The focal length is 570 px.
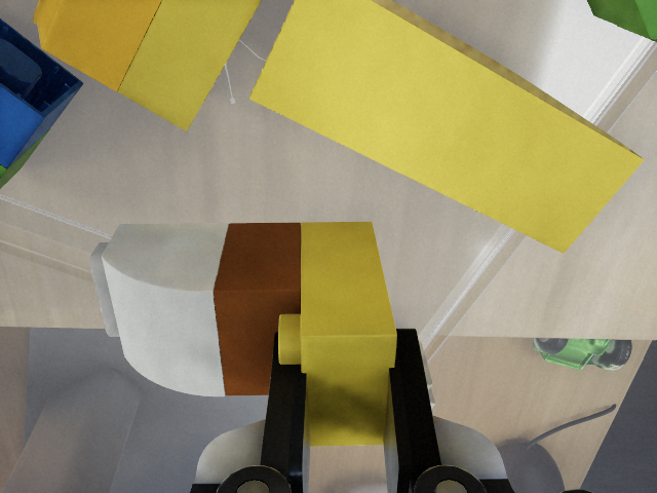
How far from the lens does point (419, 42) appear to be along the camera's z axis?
0.128 metres

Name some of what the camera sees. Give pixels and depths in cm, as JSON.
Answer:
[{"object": "multicolored toy block", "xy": [167, 309], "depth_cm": 12.8}, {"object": "long yellow toy block", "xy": [359, 86], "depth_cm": 13.3}]

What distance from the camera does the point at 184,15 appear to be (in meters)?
0.133

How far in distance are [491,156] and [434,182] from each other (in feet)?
0.050

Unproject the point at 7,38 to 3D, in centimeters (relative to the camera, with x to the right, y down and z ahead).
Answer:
(-9.2, -5.9, 16.3)

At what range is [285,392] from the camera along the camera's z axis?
0.366 ft

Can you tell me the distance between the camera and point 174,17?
0.133 m

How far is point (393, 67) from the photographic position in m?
0.131

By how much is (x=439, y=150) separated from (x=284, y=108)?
0.040 m

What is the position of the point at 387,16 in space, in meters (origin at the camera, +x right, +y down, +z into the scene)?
(0.013, -0.050, 0.125)

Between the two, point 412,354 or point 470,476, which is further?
point 412,354

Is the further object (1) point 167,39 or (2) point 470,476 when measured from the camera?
(1) point 167,39

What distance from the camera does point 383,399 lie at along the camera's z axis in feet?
0.396

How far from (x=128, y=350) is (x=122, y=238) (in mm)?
29

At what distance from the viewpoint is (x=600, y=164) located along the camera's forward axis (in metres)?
0.146

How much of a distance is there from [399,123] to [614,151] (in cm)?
5.6

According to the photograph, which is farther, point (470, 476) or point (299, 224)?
point (299, 224)

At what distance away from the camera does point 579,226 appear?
0.156 metres
